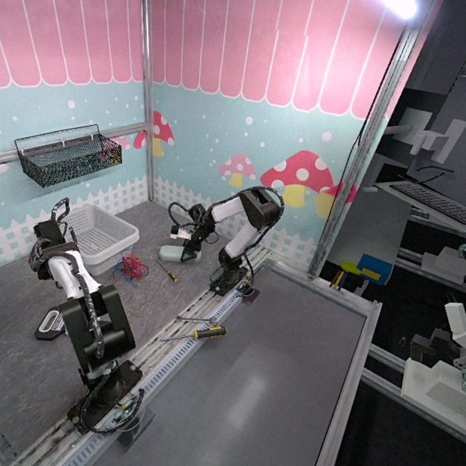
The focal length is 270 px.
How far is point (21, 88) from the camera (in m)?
0.976
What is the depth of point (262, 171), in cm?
117.9
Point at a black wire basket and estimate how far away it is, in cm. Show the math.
Pixel: (27, 166)
Endpoints: (21, 166), (110, 139)
Apparent size = √((110 − 21)² + (166 − 139)²) = 93 px
Physical size ≈ 37.5 cm
Depth = focal length × physical size ÷ apparent size = 270 × 37.5 ÷ 93 = 108.9 cm
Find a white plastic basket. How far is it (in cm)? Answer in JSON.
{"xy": [90, 208], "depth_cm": 130.6}
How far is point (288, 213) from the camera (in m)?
1.192
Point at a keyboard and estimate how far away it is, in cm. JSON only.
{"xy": [441, 204], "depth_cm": 94.9}
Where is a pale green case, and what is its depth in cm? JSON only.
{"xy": [171, 255], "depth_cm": 119.8}
